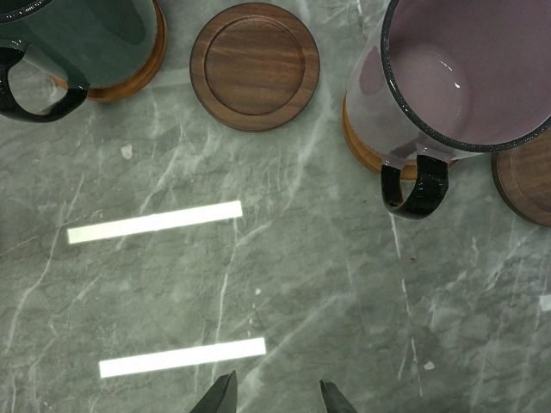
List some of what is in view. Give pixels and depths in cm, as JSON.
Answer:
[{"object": "dark brown coaster", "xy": [257, 84], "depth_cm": 24.1}]

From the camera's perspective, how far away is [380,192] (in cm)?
24.3

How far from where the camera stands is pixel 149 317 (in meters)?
0.24

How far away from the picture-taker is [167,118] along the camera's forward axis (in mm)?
245

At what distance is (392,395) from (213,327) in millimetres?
131

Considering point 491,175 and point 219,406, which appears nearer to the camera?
point 219,406

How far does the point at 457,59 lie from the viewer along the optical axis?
221 millimetres

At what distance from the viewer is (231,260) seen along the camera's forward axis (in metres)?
0.24

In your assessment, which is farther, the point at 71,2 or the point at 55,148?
the point at 55,148

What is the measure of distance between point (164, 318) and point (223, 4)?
22.7cm

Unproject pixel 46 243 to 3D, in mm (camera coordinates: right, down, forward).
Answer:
(-160, 26, 241)

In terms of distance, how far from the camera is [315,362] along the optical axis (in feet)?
0.78

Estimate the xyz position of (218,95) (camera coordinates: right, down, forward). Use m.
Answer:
(-0.040, -0.078, 0.240)

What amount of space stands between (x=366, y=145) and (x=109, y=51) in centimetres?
16.2

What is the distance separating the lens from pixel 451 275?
24.0 cm

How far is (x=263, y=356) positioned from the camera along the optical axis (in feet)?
0.78

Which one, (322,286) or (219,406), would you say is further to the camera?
(322,286)

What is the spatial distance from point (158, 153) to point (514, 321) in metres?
0.27
